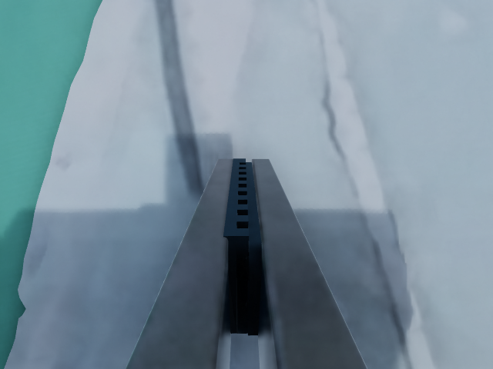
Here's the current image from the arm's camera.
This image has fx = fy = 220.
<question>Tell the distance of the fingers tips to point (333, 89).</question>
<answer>~68 millimeters</answer>
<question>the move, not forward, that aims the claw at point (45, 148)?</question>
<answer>94 millimeters to the left, then 6 millimeters up</answer>
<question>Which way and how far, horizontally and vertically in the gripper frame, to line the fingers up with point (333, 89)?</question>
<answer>42 millimeters to the right, then 32 millimeters up</answer>
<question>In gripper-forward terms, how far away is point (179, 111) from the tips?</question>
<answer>~41 millimeters</answer>
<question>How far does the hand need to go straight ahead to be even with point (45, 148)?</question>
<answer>~35 millimeters</answer>
